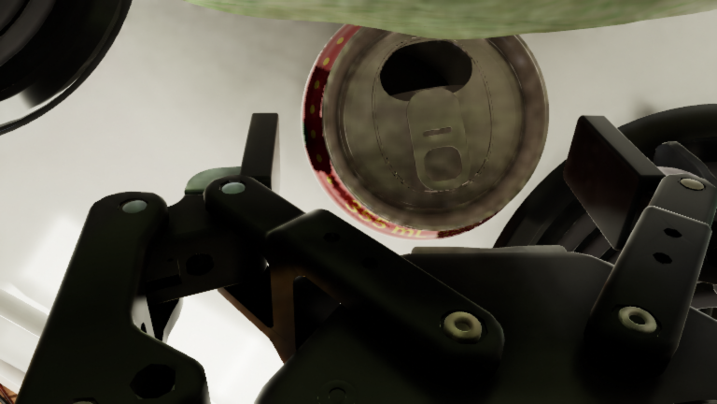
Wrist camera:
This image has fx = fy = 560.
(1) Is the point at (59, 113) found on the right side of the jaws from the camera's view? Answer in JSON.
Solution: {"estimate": false}
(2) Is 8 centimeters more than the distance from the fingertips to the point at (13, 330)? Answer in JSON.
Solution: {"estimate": false}
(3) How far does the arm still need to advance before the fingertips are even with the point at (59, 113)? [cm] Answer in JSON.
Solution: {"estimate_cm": 7.8}
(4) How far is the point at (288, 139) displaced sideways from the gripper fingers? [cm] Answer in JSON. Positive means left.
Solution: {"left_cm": 4.6}
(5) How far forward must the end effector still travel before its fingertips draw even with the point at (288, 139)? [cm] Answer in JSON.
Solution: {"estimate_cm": 7.2}
